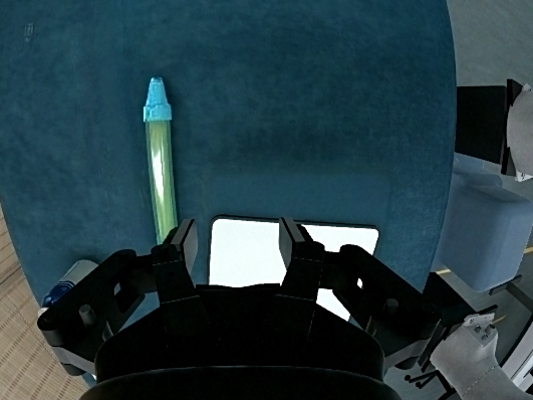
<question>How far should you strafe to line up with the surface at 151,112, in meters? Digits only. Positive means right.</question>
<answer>-0.085</answer>
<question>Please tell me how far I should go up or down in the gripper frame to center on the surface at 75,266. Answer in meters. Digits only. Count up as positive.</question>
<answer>-0.105</answer>
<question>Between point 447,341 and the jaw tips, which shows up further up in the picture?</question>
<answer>the jaw tips</answer>
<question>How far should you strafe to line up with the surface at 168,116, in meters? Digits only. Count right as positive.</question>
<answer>-0.070</answer>
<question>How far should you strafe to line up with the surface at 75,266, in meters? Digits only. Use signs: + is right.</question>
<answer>-0.220</answer>
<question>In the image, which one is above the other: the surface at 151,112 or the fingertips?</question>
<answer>the surface at 151,112</answer>
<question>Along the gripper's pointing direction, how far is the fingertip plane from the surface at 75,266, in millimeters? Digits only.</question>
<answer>111</answer>
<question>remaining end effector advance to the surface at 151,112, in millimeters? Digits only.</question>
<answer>108</answer>
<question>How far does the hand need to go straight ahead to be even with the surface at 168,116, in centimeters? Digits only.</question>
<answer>11.6</answer>
